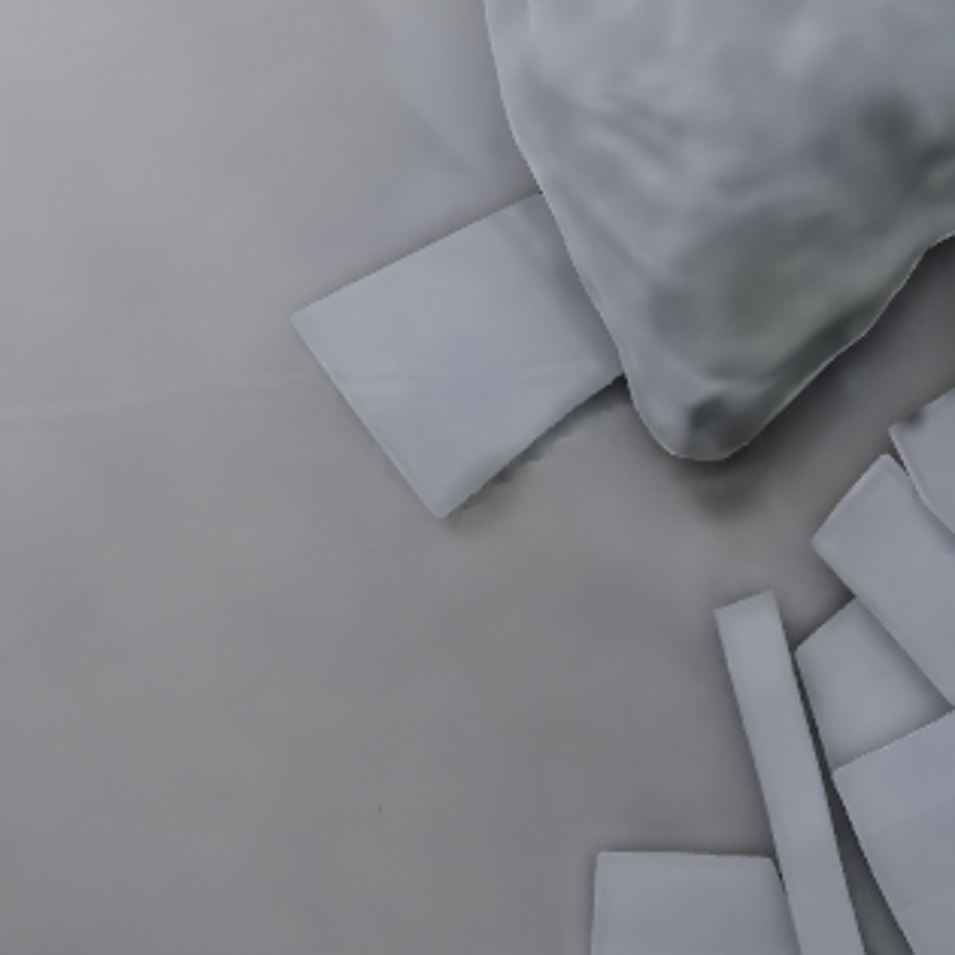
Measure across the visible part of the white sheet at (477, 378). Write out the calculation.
True size ≈ 10.9 cm
Edges: (414, 251), (517, 457)
Size in the image = √((517 − 414)² + (457 − 251)²) = 230 px
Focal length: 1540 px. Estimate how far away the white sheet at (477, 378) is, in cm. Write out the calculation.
Distance from the camera = focal length × true size / size in the image = 1540 × 10.9 / 230 = 73.0 cm
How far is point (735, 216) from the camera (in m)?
0.62
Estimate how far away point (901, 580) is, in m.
0.66
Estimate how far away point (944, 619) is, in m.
0.65
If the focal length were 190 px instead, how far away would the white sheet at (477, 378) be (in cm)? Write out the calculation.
Distance from the camera = focal length × true size / size in the image = 190 × 10.9 / 230 = 9.0 cm
